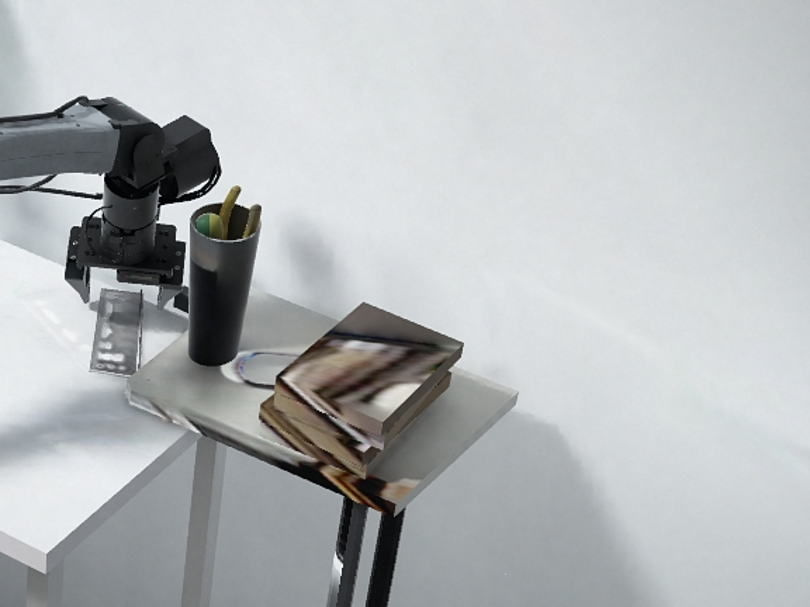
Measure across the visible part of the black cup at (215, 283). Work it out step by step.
True span ≈ 6.3 cm
Opposite edges: (188, 283), (250, 285)
Span in the image = √((250 − 188)² + (285 − 283)²) = 62 px
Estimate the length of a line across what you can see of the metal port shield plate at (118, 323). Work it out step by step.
True span ≈ 5.2 cm
Opposite edges: (95, 328), (141, 335)
Span in the image = √((141 − 95)² + (335 − 328)²) = 47 px
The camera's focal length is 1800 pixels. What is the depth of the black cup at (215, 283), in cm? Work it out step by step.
Distance = focal length × true span / span in the image = 1800 × 6.3 / 62 = 182.9 cm
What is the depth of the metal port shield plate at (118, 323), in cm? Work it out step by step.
Distance = focal length × true span / span in the image = 1800 × 5.2 / 47 = 199.1 cm
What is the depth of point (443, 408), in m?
1.877
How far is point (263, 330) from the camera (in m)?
1.965
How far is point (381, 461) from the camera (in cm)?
178.7
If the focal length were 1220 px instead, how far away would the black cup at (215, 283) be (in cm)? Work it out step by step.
Distance = focal length × true span / span in the image = 1220 × 6.3 / 62 = 124.0 cm
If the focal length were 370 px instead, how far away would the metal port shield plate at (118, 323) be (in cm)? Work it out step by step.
Distance = focal length × true span / span in the image = 370 × 5.2 / 47 = 40.9 cm
